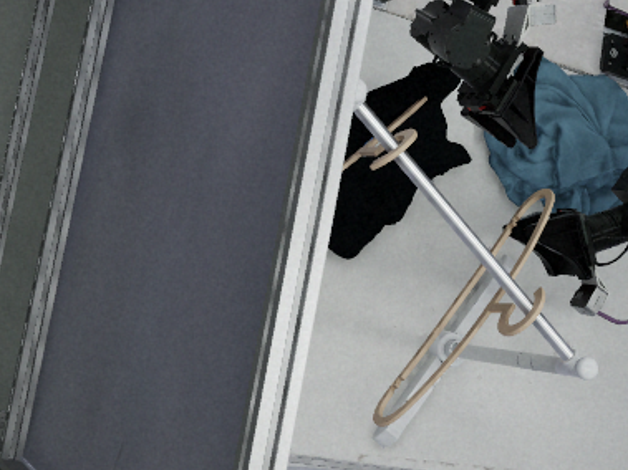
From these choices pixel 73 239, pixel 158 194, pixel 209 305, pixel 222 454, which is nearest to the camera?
pixel 222 454

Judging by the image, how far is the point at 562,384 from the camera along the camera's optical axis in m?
2.020

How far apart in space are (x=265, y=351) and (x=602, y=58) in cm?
134.9

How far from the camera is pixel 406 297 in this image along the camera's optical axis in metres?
1.906

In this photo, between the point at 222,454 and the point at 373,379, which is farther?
the point at 373,379

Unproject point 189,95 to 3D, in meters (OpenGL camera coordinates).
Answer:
(-0.133, 0.150, -1.302)

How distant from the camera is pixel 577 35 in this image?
202.8 centimetres

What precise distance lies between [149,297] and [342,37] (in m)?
0.502

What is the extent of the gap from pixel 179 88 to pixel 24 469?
623 mm

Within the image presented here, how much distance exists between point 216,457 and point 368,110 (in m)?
0.562

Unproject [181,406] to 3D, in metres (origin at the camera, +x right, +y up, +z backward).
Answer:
(-0.121, -0.157, -1.107)

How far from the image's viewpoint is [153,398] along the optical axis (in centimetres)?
119.5

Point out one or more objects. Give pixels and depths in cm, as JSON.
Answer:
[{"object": "beige hanger", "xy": [536, 308], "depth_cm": 149.9}]

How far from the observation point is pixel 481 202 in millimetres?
1958

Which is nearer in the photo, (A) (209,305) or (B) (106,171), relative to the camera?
(A) (209,305)

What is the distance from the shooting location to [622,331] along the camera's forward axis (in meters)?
2.068

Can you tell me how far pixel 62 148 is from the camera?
5.788ft

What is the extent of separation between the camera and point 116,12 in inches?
69.31
